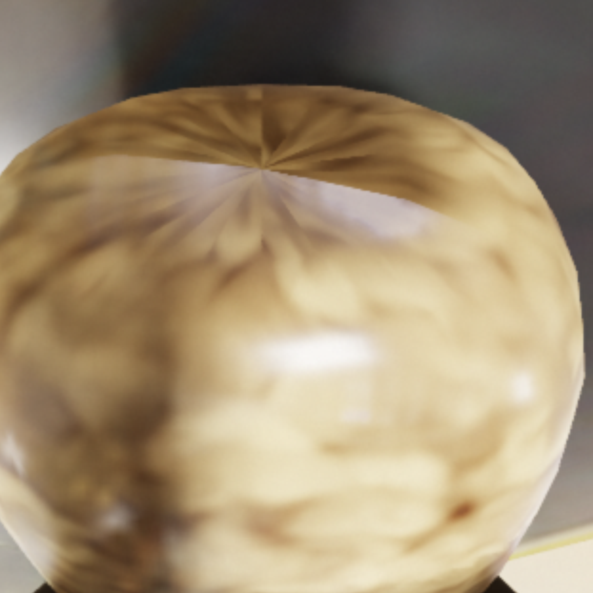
1. Check whether the distance from the camera to the filled nut bag located at <252, 494> is below 3 cm. Write 1 for yes and 0 for no.
0
2. Say how far the filled nut bag located at <252, 494> is from the spot at pixel <454, 265>.
The Euclidean distance from the filled nut bag located at <252, 494> to the spot at pixel <454, 265> measures 1.8 cm.
3. Depth estimate for the spot at pixel <487, 245>, please.
The scene depth at the spot at pixel <487, 245> is 5.2 cm.
4. Please identify which of the spot at pixel <536, 0> and the spot at pixel <142, 492> is nearest the camera.
When the spot at pixel <536, 0> and the spot at pixel <142, 492> are compared by distance to the camera, the closer is the spot at pixel <142, 492>.
5. I want to know how far the spot at pixel <433, 349> is from the camera.
The estimated depth of the spot at pixel <433, 349> from the camera is 5.0 cm.
6. Give me the depth of the spot at pixel <454, 265>.
The depth of the spot at pixel <454, 265> is 5.1 cm.
